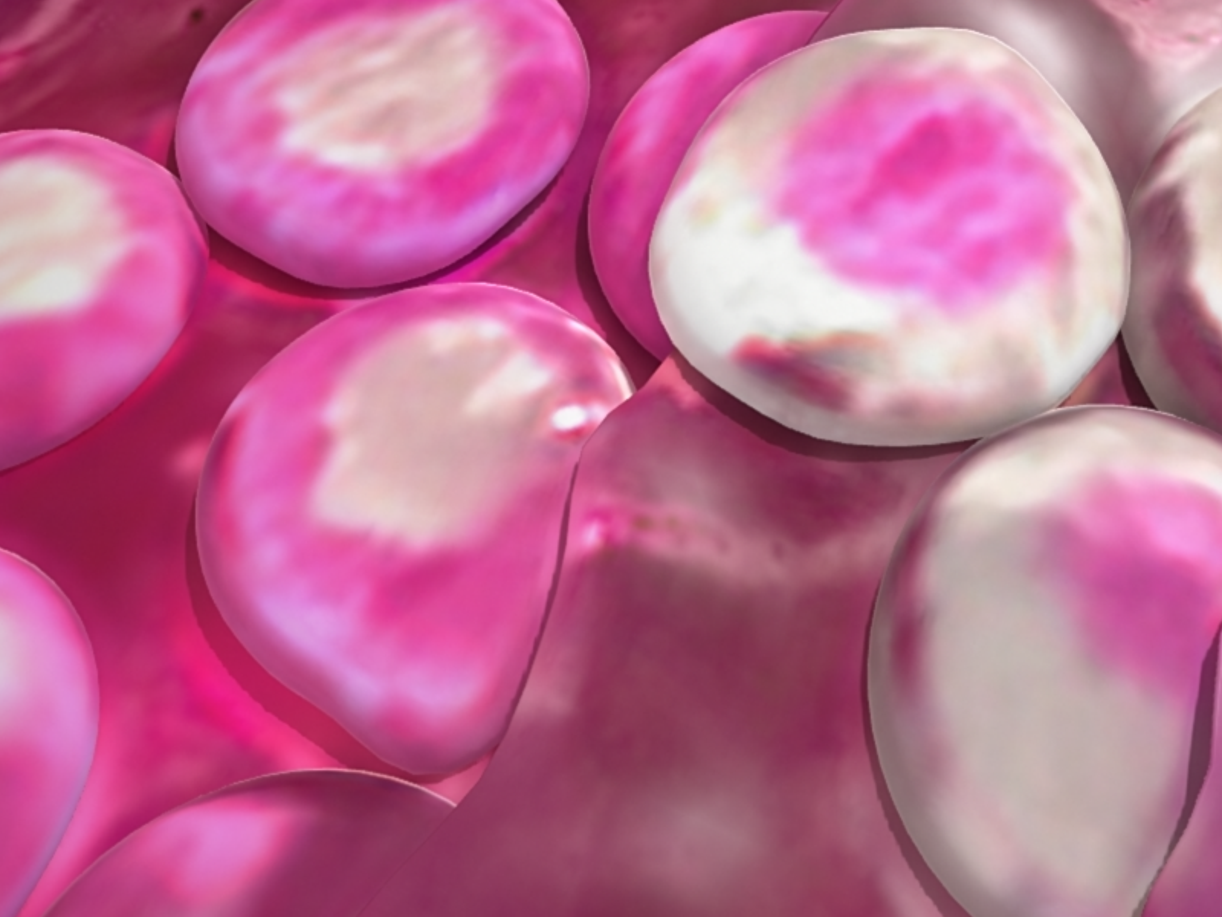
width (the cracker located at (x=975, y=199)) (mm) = 84
